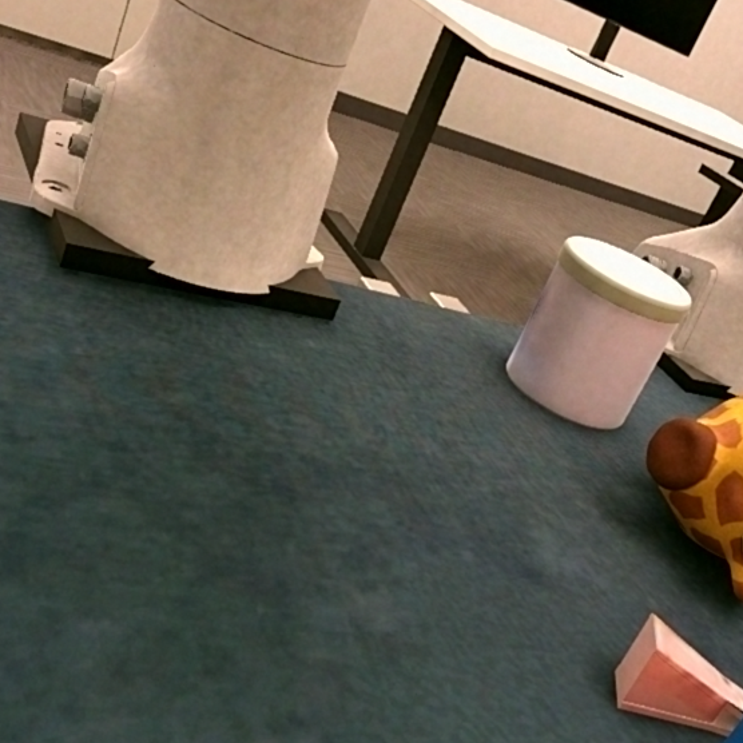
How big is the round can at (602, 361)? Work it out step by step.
Physical size ≈ 9.0 cm
Endpoints: (526, 322), (644, 383)
Apparent size = √((644 − 526)² + (383 − 322)²) = 133 px
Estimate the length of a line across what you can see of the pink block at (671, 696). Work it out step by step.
Physical size ≈ 3.5 cm
Endpoints: (654, 717), (703, 658)
Apparent size = √((703 − 654)² + (717 − 658)²) = 77 px
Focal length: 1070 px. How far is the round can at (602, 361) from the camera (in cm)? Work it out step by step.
Depth = focal length × physical size ÷ apparent size = 1070 × 9.0 ÷ 133 = 72.4 cm
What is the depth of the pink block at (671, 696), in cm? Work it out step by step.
Depth = focal length × physical size ÷ apparent size = 1070 × 3.5 ÷ 77 = 48.6 cm
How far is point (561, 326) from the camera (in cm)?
70.7
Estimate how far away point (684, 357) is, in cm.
91.7
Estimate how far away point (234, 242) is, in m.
0.629
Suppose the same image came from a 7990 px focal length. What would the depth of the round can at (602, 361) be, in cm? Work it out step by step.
Depth = focal length × physical size ÷ apparent size = 7990 × 9.0 ÷ 133 = 540.7 cm
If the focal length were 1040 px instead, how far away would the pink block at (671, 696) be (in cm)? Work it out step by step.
Depth = focal length × physical size ÷ apparent size = 1040 × 3.5 ÷ 77 = 47.3 cm
